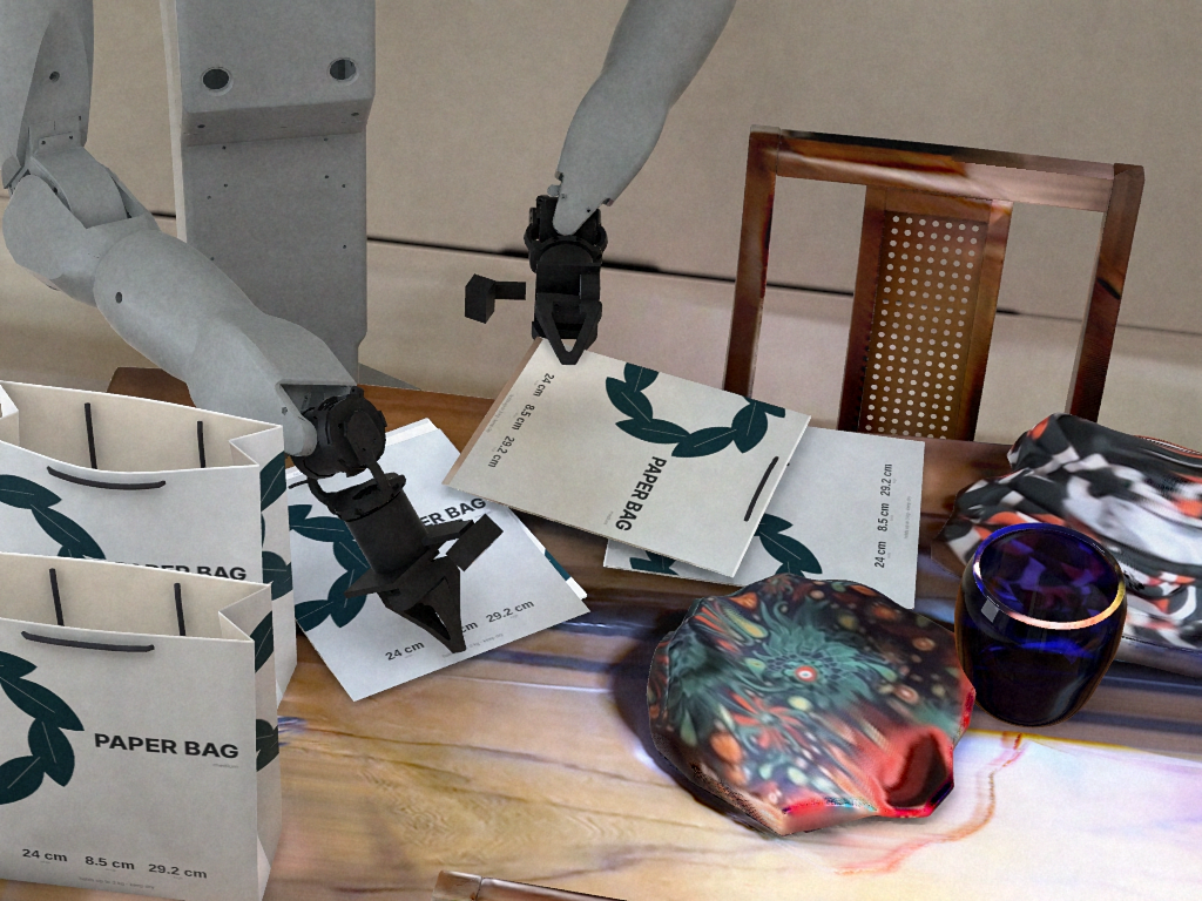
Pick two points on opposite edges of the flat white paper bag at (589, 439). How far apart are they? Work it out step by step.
Physical size ≈ 29.3 cm
Edges: (489, 408), (772, 496)
Size in pixels = sqrt((772 - 489)^2 + (496 - 408)^2) = 296 px
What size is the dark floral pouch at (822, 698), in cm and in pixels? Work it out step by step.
Physical size ≈ 28.7 cm
Edges: (649, 722), (968, 679)
Size in pixels = sqrt((968 - 649)^2 + (722 - 679)^2) = 322 px
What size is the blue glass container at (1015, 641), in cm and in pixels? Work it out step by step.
Physical size ≈ 18.1 cm
Edges: (1012, 724), (1061, 525)
Size in pixels = sqrt((1061 - 1012)^2 + (724 - 525)^2) = 205 px
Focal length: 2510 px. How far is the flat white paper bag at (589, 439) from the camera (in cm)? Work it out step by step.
Depth = focal length * physical size / size in pixels = 2510 * 29.3 / 296 = 248.5 cm
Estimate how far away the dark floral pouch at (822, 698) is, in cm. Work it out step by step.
Depth = focal length * physical size / size in pixels = 2510 * 28.7 / 322 = 223.7 cm
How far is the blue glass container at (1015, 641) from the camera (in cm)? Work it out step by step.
Depth = focal length * physical size / size in pixels = 2510 * 18.1 / 205 = 221.6 cm
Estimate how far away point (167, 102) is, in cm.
345.5
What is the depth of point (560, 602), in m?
2.299
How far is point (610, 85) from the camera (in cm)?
263.3
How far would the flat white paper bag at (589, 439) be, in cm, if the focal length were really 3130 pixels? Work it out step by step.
Depth = focal length * physical size / size in pixels = 3130 * 29.3 / 296 = 309.8 cm
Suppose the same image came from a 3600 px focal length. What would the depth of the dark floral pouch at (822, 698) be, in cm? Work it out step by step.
Depth = focal length * physical size / size in pixels = 3600 * 28.7 / 322 = 320.9 cm
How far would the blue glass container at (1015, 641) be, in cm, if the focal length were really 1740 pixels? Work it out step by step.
Depth = focal length * physical size / size in pixels = 1740 * 18.1 / 205 = 153.6 cm
